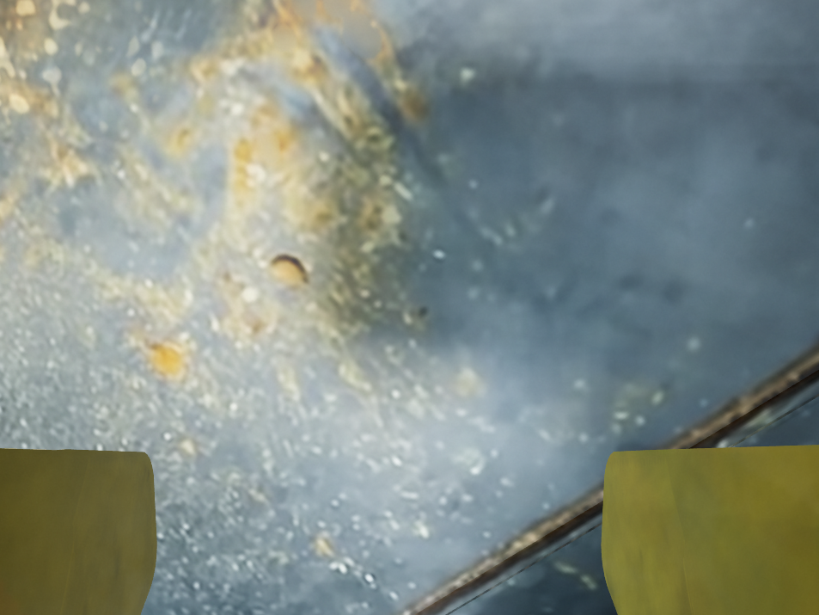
The point at [186, 122]: how do the jaws need to move on all three axes to get there?

4.4 cm to the left, 5.0 cm up, 9.2 cm forward.

Is the arm lined up on the point at [458, 112], give or take 3 cm? (yes/no)

No.

L/R offset to the point at [795, 292] from the tips?

7.8 cm to the right.

find the forward offset of the point at [458, 112] from the fingertips along the tool axis

7.3 cm.

how far in front of the tool tip is the point at [795, 292], along the approach

5.8 cm.

